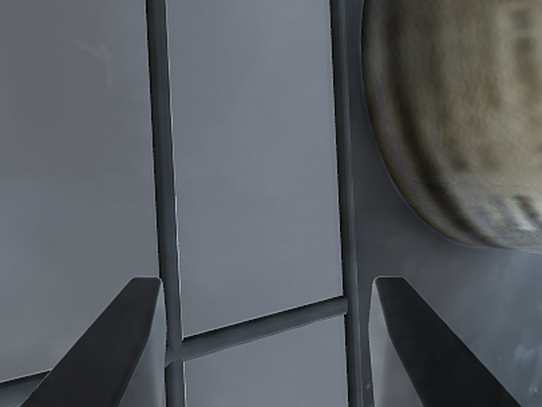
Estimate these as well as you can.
What's the range from the camera to the spot at pixel <517, 46>? Answer in inches. Round it. 10
Distance of the spot at pixel <446, 117> from the lens? Answer in inches. Round it. 11
So how far away from us is the spot at pixel <526, 90> in this picture? Answer in inches. Round it. 10
Please report the distance between the lens and the spot at pixel <424, 64>. Answer in inches. Round it. 11
I'd like to know the distance between the spot at pixel <461, 188> and the spot at pixel <526, 90>. Answer in inches. Round it. 2
how far is the spot at pixel <446, 117> from the spot at pixel <499, 151> in real life
Answer in inches. Round it. 1
